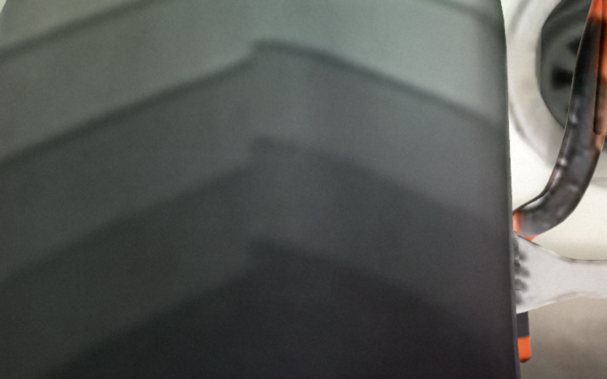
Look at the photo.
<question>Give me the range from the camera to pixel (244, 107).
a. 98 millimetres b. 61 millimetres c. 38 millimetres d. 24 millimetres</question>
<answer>a.</answer>
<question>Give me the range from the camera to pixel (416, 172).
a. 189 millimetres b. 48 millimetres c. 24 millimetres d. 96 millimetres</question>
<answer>d.</answer>
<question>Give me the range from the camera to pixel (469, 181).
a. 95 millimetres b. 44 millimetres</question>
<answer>a.</answer>
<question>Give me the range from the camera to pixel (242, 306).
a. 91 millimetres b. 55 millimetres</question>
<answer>a.</answer>
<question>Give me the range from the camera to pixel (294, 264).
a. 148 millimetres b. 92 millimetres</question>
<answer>b.</answer>
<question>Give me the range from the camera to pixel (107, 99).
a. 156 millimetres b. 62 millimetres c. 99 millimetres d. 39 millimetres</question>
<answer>c.</answer>
